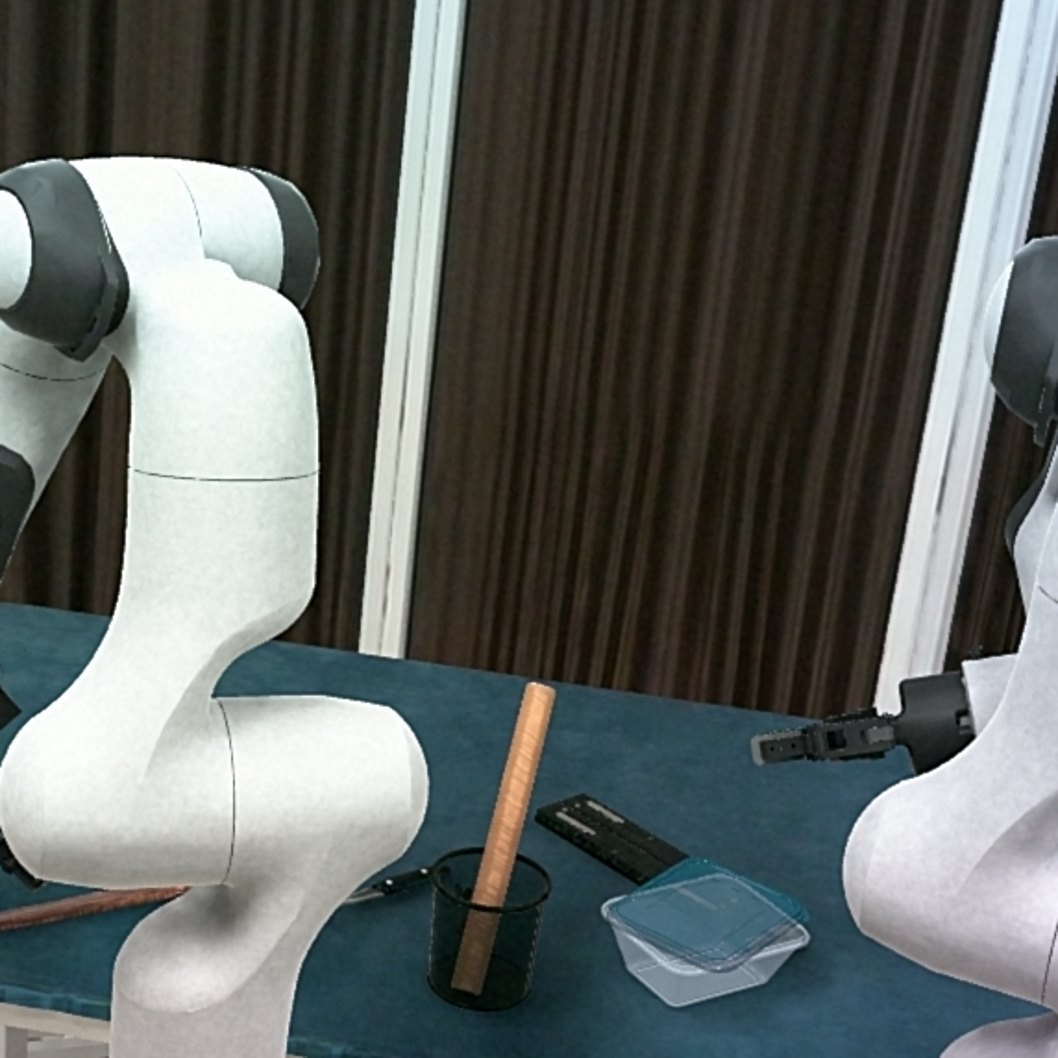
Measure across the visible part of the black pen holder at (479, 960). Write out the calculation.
Actual size ≈ 8.4 cm
Edges: (432, 927), (539, 931)
Apparent size = √((539 − 432)² + (931 − 927)²) = 107 px
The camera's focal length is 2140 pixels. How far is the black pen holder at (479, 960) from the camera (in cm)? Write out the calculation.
Distance = focal length × actual size / apparent size = 2140 × 8.4 / 107 = 168.0 cm
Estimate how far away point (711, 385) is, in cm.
243.9
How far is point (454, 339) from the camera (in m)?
2.471
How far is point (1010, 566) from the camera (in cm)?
234.0
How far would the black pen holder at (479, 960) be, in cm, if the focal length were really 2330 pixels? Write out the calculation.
Distance = focal length × actual size / apparent size = 2330 × 8.4 / 107 = 182.9 cm
